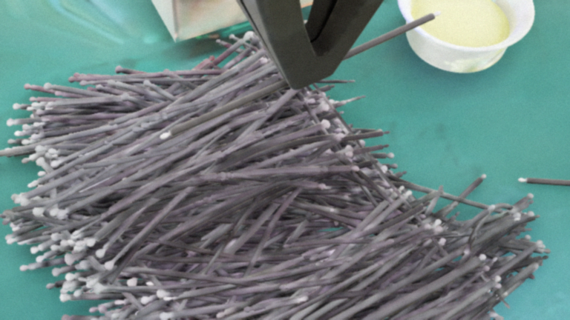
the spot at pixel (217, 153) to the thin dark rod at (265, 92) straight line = 4.0 cm
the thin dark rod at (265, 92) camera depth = 23.9 cm
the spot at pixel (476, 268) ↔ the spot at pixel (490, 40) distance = 10.5 cm
